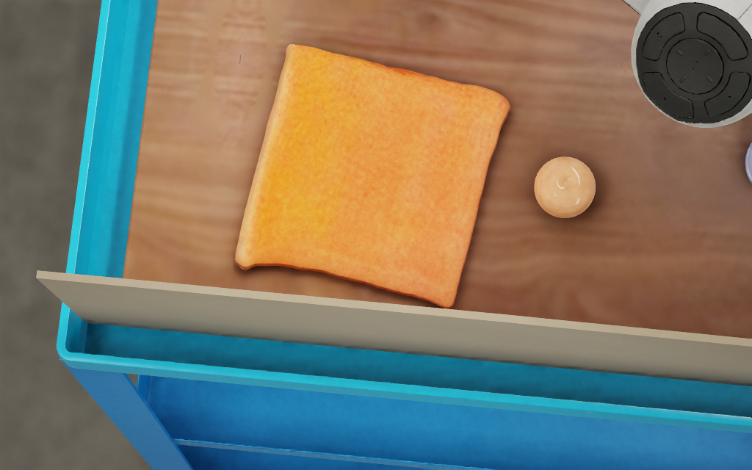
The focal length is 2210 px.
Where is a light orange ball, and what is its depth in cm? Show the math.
Position in the image: (574, 181)
Edge pixels: (565, 156), (565, 218)
Apparent span = 218 - 156 = 62 px
Real span ≈ 4.0 cm
Distance = focal length · real span / apparent span = 2210 · 4.0 / 62 = 142.6 cm
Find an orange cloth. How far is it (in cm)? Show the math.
Position in the image: (325, 192)
Edge pixels: (259, 154), (478, 205)
Apparent span = √((478 - 259)² + (205 - 154)²) = 225 px
Real span ≈ 14.9 cm
Distance = focal length · real span / apparent span = 2210 · 14.9 / 225 = 146.4 cm
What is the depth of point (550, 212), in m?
1.45
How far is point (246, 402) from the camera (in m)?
1.86
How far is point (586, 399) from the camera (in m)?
1.48
